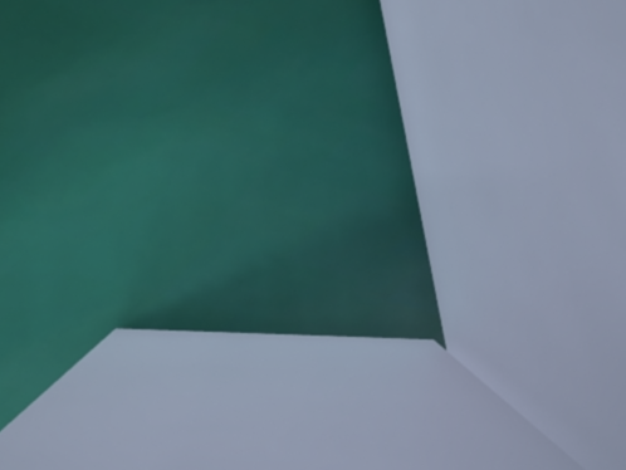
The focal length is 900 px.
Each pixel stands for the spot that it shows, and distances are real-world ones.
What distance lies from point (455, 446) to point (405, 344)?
123mm

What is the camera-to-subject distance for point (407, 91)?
0.289 metres

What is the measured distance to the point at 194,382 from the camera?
225mm

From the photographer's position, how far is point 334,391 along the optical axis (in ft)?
0.730

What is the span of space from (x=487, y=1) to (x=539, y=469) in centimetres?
9.1

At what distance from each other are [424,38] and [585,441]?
12.1cm

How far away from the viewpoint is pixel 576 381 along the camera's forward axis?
0.565 feet

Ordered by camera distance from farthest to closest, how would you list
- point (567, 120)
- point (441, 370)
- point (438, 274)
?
point (438, 274) > point (441, 370) > point (567, 120)

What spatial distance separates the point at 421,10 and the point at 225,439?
0.131 meters

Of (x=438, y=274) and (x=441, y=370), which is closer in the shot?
(x=441, y=370)

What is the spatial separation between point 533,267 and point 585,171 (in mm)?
43

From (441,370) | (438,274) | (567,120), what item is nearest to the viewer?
(567,120)

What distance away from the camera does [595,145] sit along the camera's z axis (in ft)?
0.457

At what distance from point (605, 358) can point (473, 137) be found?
7.7cm

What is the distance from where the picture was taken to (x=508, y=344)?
0.221m

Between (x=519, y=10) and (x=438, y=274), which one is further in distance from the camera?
(x=438, y=274)

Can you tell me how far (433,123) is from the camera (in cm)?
26.0

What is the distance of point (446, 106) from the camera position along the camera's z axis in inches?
9.33

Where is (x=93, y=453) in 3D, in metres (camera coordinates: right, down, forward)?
(-0.040, 0.040, 0.161)

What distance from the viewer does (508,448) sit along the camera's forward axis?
178 millimetres

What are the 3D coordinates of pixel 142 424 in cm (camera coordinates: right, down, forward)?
(-3.5, 3.9, 18.3)

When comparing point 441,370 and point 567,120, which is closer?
point 567,120

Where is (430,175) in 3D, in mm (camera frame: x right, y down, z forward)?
(36, -18, 279)
